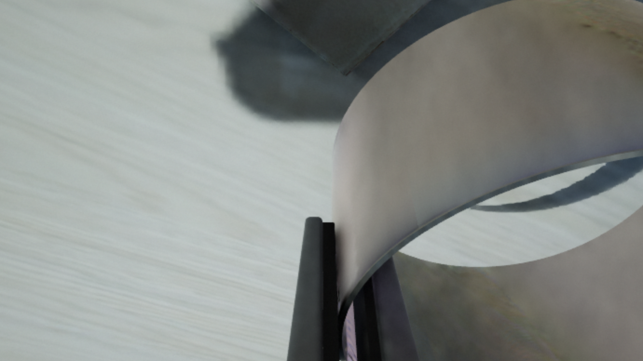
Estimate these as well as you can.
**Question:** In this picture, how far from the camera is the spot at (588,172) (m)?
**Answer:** 0.209 m

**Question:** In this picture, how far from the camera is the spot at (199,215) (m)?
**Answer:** 0.233 m

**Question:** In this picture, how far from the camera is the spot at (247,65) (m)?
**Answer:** 0.176 m

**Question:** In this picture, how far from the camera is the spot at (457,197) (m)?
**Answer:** 0.086 m

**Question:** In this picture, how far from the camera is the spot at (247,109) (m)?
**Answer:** 0.189 m

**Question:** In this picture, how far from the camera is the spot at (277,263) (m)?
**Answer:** 0.259 m

